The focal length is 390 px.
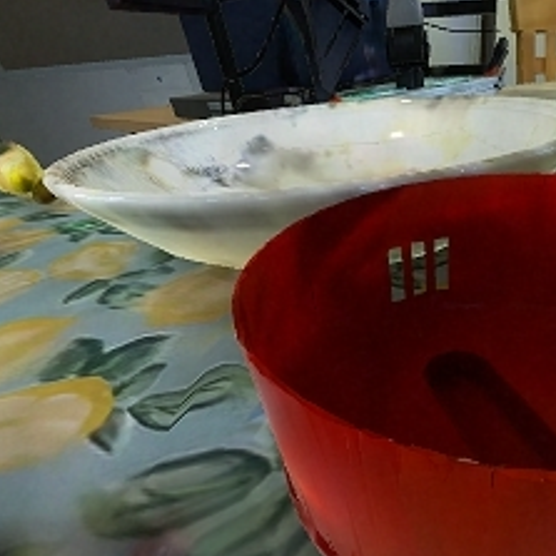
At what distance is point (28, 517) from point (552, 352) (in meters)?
0.18

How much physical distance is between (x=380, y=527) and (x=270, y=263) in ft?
0.23

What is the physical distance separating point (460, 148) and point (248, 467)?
339 mm

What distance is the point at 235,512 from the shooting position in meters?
0.12

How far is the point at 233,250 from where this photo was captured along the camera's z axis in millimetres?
199

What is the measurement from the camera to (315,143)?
43.8 centimetres

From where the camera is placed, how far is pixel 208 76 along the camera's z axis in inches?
49.40

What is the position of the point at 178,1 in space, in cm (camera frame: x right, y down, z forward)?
(-10.7, -39.3, 78.4)

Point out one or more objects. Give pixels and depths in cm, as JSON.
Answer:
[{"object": "bananas", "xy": [8, 175], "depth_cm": 53.9}]

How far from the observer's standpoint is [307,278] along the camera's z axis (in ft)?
0.39

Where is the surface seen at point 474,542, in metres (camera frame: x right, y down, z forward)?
(0.024, 0.032, 0.037)

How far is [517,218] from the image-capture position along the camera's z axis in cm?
12.3

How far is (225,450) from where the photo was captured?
5.54 inches

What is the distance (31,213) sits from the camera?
53.6cm
